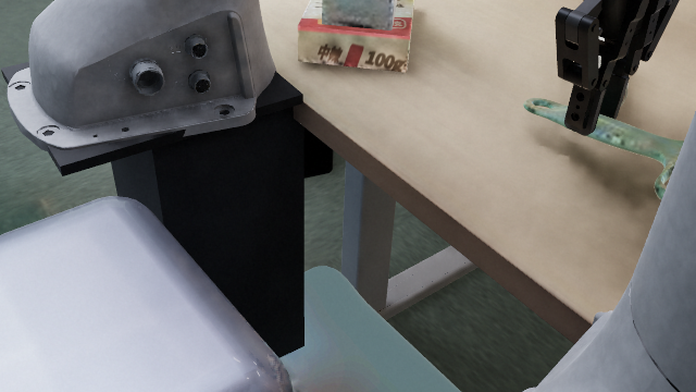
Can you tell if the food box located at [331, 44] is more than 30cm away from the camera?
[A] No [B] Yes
[B]
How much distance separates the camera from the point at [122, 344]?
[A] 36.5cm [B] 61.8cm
[A]
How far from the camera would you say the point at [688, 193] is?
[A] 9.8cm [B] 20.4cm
[B]
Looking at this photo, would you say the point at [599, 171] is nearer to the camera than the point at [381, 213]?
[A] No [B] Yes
[B]
